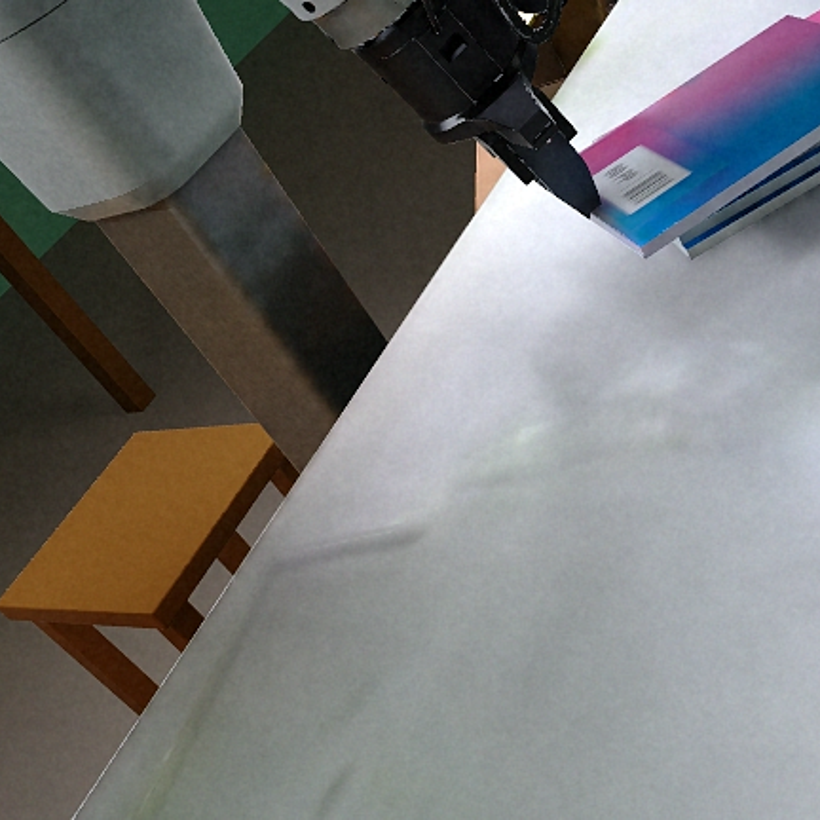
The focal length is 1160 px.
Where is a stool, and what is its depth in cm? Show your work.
Position in the image: (166, 505)
Endpoints: (70, 656), (244, 423)
Size in the image = √((244 - 70)² + (656 - 423)²) = 291 px
Real size ≈ 36.6 cm
Depth = focal length · real size / size in the image = 1160 · 36.6 / 291 = 145.9 cm
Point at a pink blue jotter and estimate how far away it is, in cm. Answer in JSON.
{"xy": [707, 122], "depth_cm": 68.7}
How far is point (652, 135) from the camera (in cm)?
70.5
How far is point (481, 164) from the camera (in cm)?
132.0
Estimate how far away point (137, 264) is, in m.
0.893
